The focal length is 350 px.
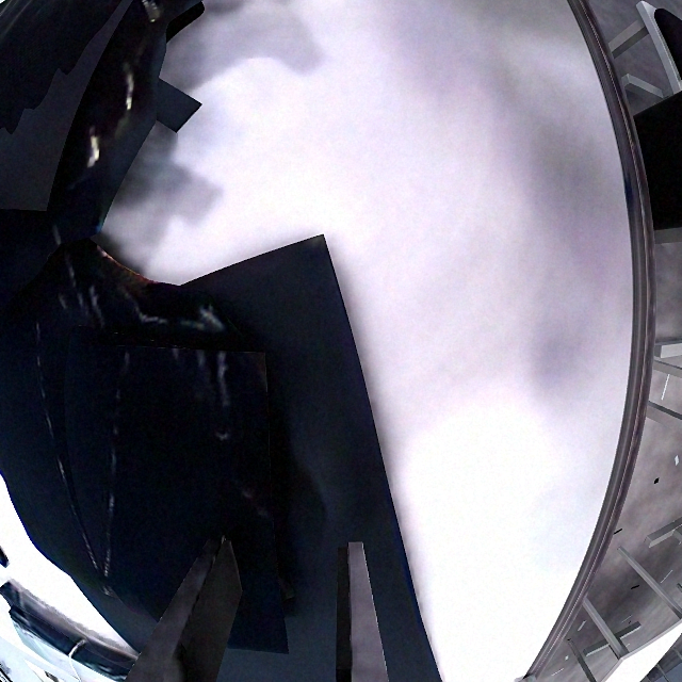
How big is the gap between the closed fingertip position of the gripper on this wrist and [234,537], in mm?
19

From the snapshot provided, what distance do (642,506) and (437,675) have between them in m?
1.58

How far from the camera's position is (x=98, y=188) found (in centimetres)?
8.0

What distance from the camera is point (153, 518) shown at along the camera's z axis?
3.70 inches

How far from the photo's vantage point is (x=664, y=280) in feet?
2.75

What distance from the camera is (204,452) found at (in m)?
0.09

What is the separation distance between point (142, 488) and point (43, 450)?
5.5 centimetres

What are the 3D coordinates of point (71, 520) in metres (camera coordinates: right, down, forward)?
(-0.114, 0.076, 0.103)

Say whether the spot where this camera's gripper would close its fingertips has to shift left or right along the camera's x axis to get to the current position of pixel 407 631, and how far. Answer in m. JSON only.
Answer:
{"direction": "right", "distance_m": 0.048}

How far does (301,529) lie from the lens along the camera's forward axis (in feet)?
0.37

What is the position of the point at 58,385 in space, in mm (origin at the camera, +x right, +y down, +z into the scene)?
(-101, 16, 96)

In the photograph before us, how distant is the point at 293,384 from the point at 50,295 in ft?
0.31

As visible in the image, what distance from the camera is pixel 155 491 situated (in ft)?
0.30

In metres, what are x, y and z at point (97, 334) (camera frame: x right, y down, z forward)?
(-0.074, -0.002, 0.089)

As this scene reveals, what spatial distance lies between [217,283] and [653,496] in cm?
177.9

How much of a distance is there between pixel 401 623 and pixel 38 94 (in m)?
0.26

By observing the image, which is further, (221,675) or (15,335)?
(221,675)

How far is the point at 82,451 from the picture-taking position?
0.297 ft

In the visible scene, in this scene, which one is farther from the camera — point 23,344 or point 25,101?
point 23,344

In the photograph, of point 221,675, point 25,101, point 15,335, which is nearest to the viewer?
point 25,101

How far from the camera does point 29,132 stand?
0.07 meters

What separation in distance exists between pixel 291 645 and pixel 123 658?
0.14 meters

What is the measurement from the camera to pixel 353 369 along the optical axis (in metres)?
0.10

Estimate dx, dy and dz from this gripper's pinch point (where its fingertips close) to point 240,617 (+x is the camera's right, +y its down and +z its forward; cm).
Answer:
(-2.3, 3.7, 1.2)

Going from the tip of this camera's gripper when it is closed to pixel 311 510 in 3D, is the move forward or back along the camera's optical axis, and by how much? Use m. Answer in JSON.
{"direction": "forward", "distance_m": 0.022}

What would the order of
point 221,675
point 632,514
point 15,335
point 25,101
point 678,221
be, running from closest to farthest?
point 25,101
point 15,335
point 221,675
point 678,221
point 632,514

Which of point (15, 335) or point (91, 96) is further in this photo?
point (15, 335)
